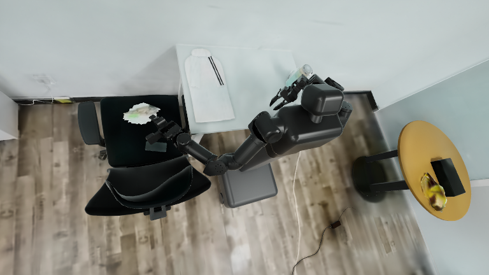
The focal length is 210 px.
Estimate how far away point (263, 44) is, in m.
1.586
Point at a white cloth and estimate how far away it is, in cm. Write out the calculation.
Pixel: (207, 67)
Endpoints: (189, 88), (225, 81)
Size in the image = √((225 - 189)² + (88 - 81)²) = 37 px
True size ≈ 24.1 cm
Distance from the camera = focal length × true size / size in the image = 210 × 24.1 / 37 = 136.8 cm
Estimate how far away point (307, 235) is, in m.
2.118
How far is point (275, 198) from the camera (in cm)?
212.0
